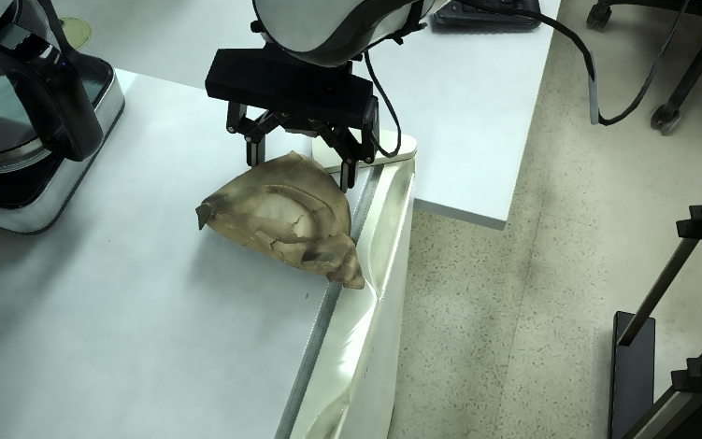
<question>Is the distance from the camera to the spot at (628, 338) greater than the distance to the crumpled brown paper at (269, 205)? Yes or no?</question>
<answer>yes</answer>
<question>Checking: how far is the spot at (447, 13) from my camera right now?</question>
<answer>Looks like 45.3 in.</answer>
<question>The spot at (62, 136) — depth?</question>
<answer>Its depth is about 31.0 in.</answer>
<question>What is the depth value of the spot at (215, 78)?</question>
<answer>Depth: 26.3 in.</answer>
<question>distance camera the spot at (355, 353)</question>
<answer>Somewhere near 30.0 in.</answer>
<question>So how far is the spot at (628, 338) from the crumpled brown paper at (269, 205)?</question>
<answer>It comes to 27.8 in.</answer>
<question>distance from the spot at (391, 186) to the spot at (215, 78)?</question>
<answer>My estimate is 10.6 in.</answer>
